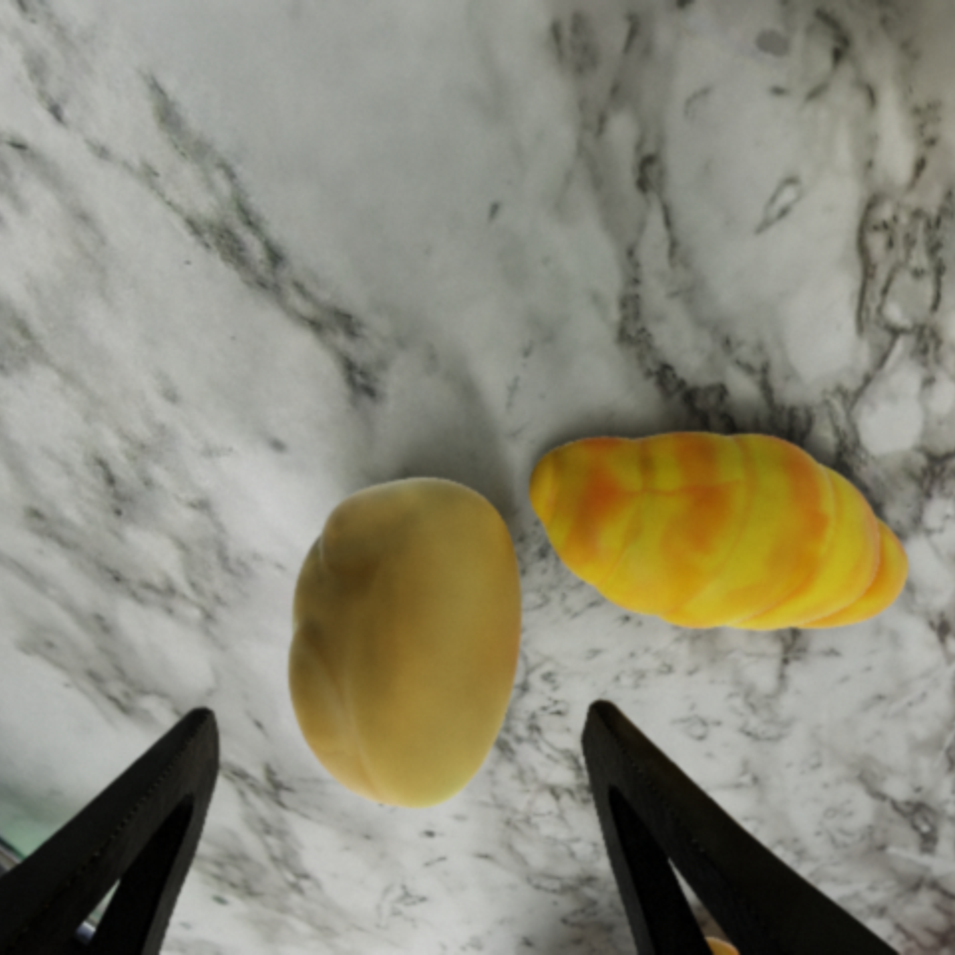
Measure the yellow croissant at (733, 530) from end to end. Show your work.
Actual size ≈ 11.0 cm
Opposite edges: (543, 525), (895, 536)
Size in the image = √((895 − 543)² + (536 − 525)²) = 352 px
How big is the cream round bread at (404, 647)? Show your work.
Actual size ≈ 6.8 cm
Opposite edges: (392, 805), (417, 477)
Size in the image = √((417 − 392)² + (805 − 477)²) = 329 px
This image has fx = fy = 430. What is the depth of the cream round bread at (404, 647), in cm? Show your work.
Depth = focal length × actual size ÷ size in the image = 430 × 6.8 ÷ 329 = 8.9 cm
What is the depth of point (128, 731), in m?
0.162
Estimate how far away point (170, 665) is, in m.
0.156
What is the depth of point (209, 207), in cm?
12.0
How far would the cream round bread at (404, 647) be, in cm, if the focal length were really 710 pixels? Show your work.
Depth = focal length × actual size ÷ size in the image = 710 × 6.8 ÷ 329 = 14.7 cm
